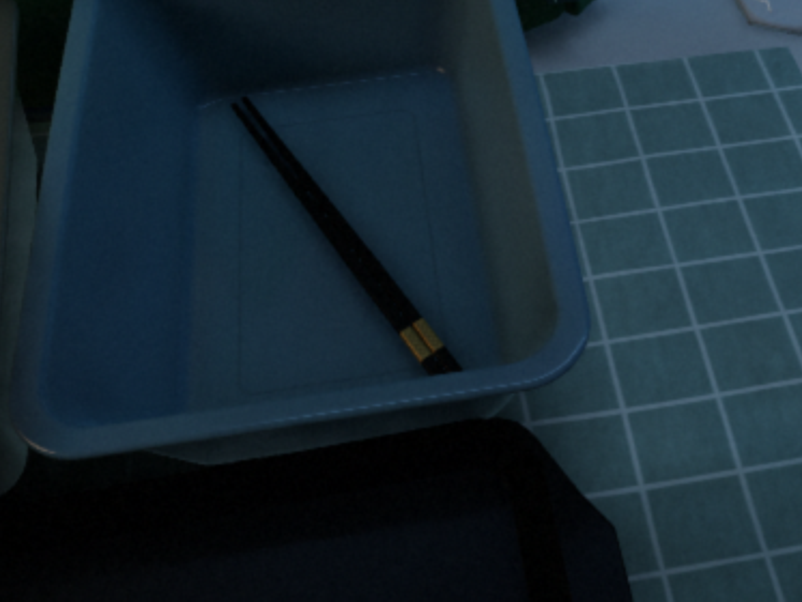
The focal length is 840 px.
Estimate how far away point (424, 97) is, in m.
0.526
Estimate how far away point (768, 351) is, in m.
0.436
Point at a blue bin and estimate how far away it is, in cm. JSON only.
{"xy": [237, 321], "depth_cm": 44.2}
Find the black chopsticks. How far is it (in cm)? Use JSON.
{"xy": [321, 222], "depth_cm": 46.7}
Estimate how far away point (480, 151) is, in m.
0.468
